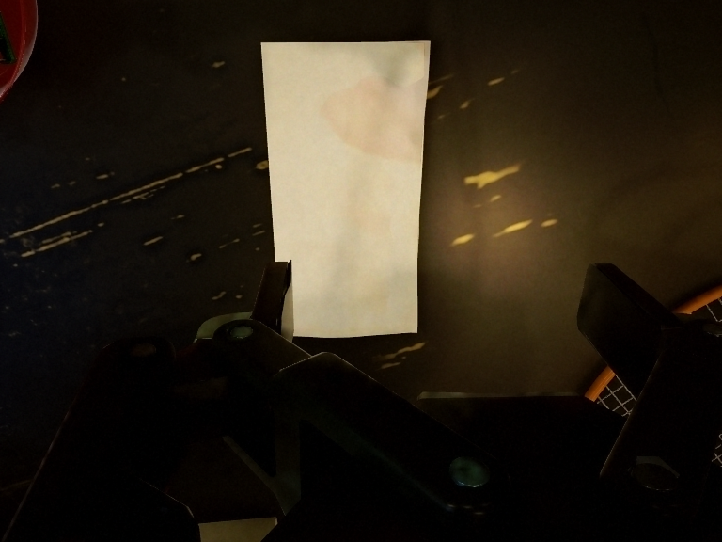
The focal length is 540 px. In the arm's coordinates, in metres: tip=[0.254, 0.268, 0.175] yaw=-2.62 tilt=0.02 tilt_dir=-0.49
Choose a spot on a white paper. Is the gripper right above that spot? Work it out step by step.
White paper: pixel (327, 106)
Spot straight below the gripper: (393, 175)
Error right in the picture ~ -0.035 m
Error up in the picture ~ 0.035 m
Picture right, in the arm's axes = (cos(yaw), sin(yaw)) = (cos(-2.62), sin(-2.62)) = (-0.867, -0.498)
Picture up, in the arm's axes = (-sin(yaw), cos(yaw)) = (0.498, -0.867)
Move = error right * picture right + error up * picture up = -0.035 * (-0.867, -0.498) + 0.035 * (0.498, -0.867) = (0.048, -0.013) m
Target = tip + move = (0.254, 0.268) + (0.048, -0.013) = (0.302, 0.255) m
Distance to move = sqrt(0.048**2 + (-0.013)**2) = 0.050 m
Lined up (within 0.02 m)? 0.050 >= 0.02, so no
